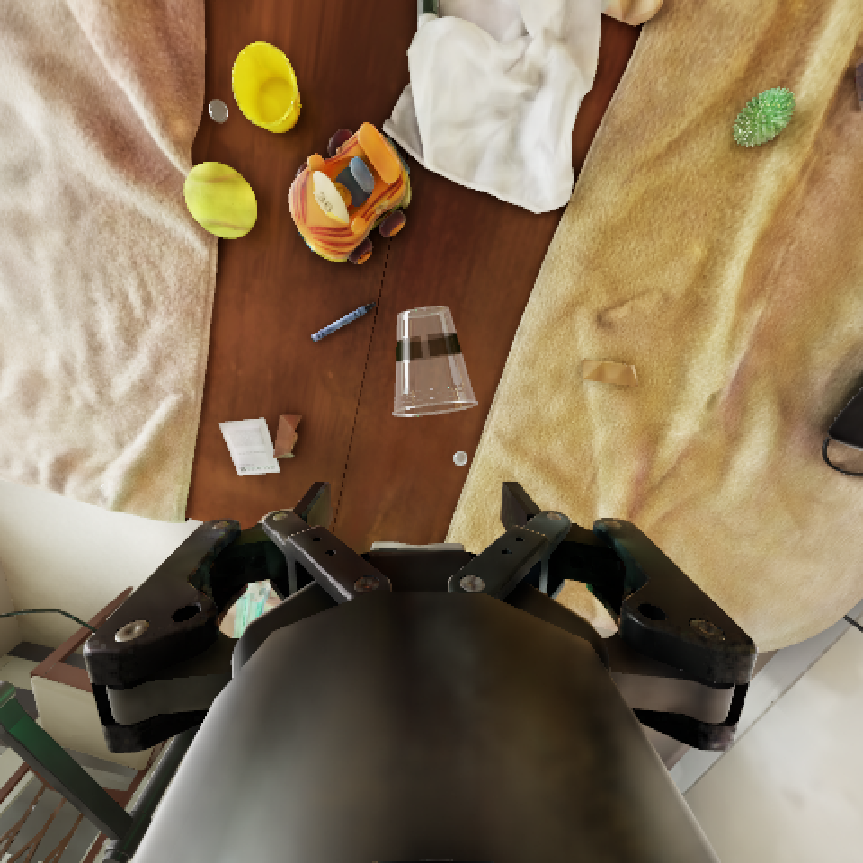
Relative to the gripper's current aim, how far over and up or down is the yellow tennis ball located at (218, 187) (m)? Left 0.183 m; up 0.220 m.
side-to-side offset of the yellow hollow cylinder located at (270, 74) from fingertips
In m, please. Left 0.140 m.
What's the horizontal offset of the white crumpled sheet located at (473, 105) from the tool tip in this view (m)? Right 0.056 m.
Project the fingertip-to-green spiky ball located at (750, 121) vector onto the approach axis: how long is it (m)? 0.186 m.
What side-to-side motion aligns the claw with point (335, 249) (m)? Left 0.079 m.
